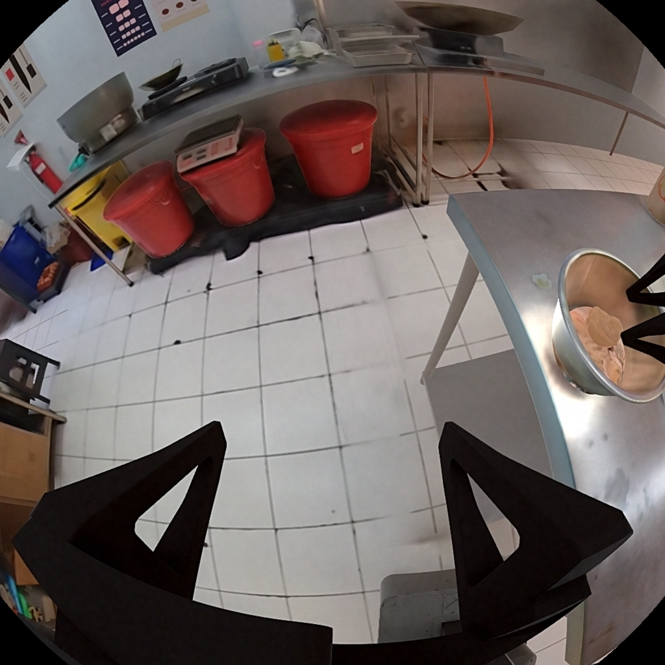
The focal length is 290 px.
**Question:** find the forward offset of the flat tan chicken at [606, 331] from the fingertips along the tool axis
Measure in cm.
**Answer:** ~12.5 cm

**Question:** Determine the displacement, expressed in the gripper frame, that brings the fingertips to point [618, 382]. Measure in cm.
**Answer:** 32.1 cm right, 5.9 cm down, 10.4 cm forward

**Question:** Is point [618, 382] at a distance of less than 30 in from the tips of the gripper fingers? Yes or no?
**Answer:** yes

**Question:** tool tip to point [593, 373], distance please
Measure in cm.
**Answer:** ~23.0 cm

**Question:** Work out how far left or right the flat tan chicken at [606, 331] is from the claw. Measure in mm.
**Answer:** 287 mm right

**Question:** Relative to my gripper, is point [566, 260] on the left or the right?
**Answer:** right

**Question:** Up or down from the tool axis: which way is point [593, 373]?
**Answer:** down

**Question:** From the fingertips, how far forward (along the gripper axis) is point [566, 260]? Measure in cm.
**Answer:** ~16.1 cm

